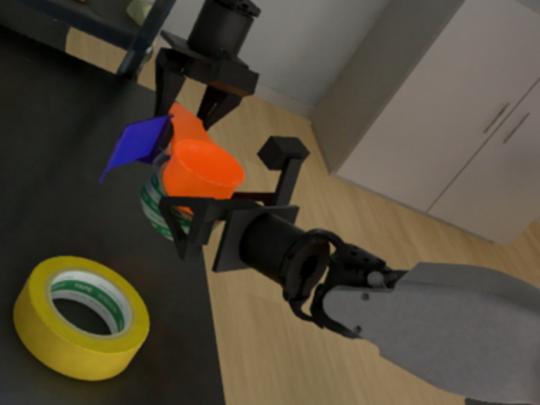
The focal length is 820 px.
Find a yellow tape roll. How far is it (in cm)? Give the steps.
Pixel: (115, 306)
Opposite edges: (24, 286), (136, 350)
Span in the image = sqrt((136 - 24)^2 + (350 - 286)^2) = 129 px
Real span: about 11.3 cm
Depth = focal length * real span / span in the image = 820 * 11.3 / 129 = 71.8 cm
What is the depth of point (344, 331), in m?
0.714
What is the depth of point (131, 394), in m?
0.727
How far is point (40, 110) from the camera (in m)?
1.010
